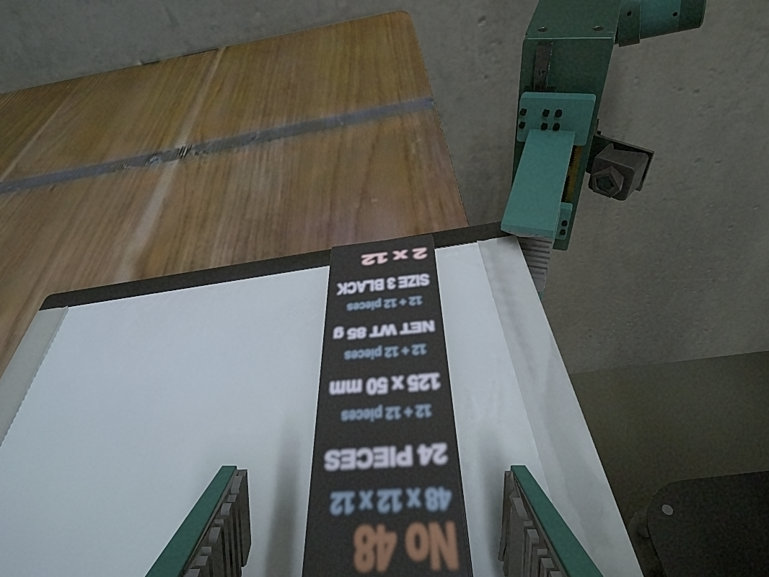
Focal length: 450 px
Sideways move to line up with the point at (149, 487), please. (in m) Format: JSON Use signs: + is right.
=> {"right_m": -0.092}
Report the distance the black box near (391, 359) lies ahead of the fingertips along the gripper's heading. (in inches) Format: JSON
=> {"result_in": 1.5}
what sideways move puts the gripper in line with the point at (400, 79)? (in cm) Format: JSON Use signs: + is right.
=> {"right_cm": 2.4}
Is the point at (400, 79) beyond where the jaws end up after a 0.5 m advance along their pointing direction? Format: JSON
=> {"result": false}
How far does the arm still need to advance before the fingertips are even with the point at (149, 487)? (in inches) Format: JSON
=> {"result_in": 2.2}
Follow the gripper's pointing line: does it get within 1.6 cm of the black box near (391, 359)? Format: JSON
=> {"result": false}
